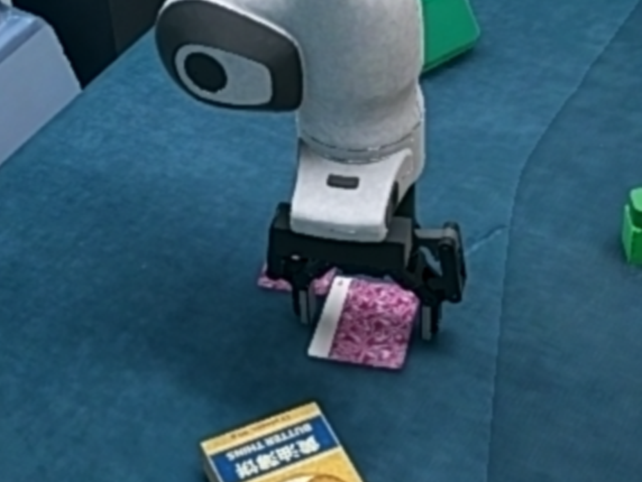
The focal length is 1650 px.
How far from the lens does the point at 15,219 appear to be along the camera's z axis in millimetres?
1380

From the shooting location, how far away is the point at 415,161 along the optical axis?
1129 millimetres

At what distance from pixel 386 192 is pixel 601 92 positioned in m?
0.443

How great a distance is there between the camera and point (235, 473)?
1134mm

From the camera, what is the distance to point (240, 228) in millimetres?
1360

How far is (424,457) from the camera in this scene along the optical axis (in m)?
1.175

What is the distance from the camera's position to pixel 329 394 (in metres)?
1.222

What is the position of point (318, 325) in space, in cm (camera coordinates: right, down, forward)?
(-0.2, 6.5, 127.1)

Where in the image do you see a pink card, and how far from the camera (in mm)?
(368, 340), 1254 mm

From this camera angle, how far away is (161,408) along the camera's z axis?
1.219 meters

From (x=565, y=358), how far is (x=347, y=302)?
17.4 centimetres

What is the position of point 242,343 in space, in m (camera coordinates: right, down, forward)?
(-0.060, 0.078, 1.264)

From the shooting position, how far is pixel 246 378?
1.238 meters

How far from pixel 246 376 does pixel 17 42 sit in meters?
0.576
